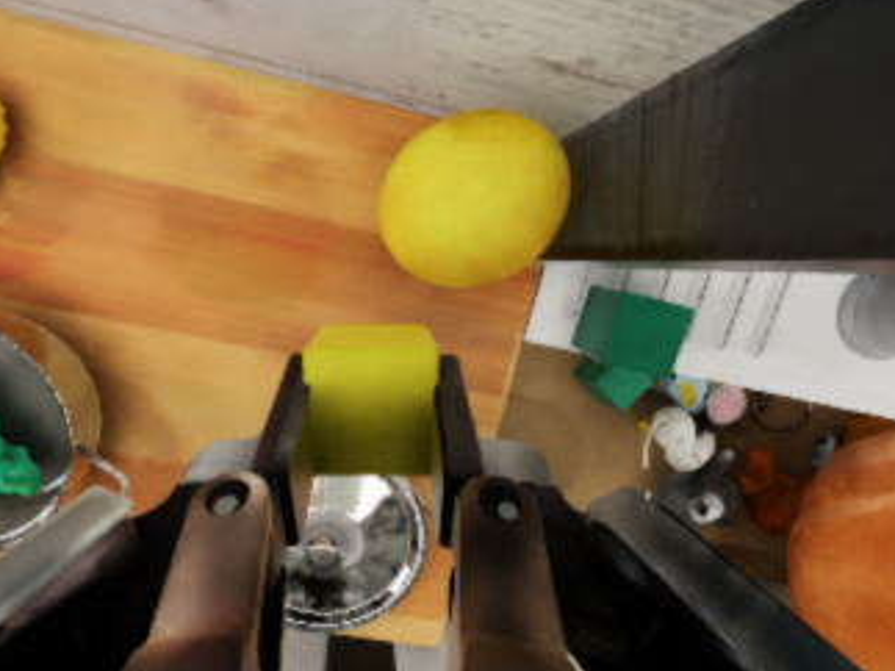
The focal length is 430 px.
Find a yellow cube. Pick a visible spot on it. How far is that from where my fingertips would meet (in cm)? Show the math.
Where the fingertips would meet: at (373, 389), depth ≈ 11.2 cm
Yellow cube: at (350, 411), depth ≈ 9.3 cm
Forward = object depth - fingertip depth = 9.3 - 11.2 = -1.9 cm
Right of the fingertips ≈ -0.4 cm
Down from the fingertips ≈ 0.2 cm
Total distance = √(forward² + right² + down²) = √((-1.9)² + (-0.4)² + 0.2²) = 2.0 cm
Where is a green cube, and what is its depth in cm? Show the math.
Position in the image: (619, 325)
Edge pixels: (622, 368), (641, 294)
Size in the image = √((641 - 622)² + (368 - 294)²) = 76 px
True size ≈ 2.9 cm
Depth = focal length · true size / size in the image = 430 · 2.9 / 76 = 16.4 cm
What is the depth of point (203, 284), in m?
0.185
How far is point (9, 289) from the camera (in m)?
0.182
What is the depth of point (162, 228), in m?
0.180
